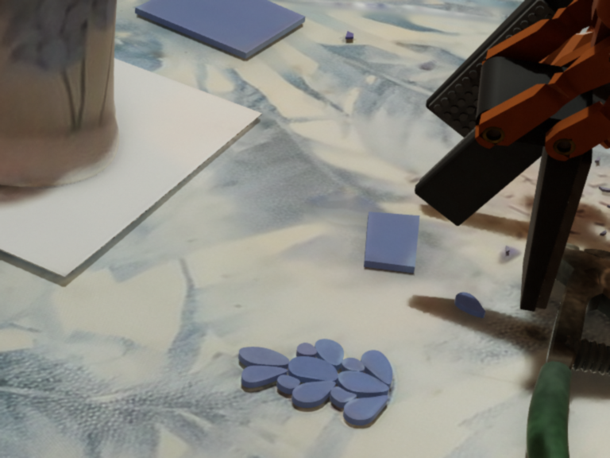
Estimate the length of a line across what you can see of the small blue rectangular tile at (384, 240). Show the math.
Physical size ≈ 2.0 cm
Edges: (366, 239), (416, 244)
Size in the image = sqrt((416 - 366)^2 + (244 - 239)^2) = 50 px
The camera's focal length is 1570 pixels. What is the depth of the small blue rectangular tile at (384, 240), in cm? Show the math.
Distance from the camera = focal length * physical size / size in the image = 1570 * 2.0 / 50 = 62.8 cm
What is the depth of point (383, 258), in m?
0.597
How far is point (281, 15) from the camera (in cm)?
75.4
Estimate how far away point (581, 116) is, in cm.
41.1
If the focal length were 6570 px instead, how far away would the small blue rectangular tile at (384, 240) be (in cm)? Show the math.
Distance from the camera = focal length * physical size / size in the image = 6570 * 2.0 / 50 = 262.8 cm
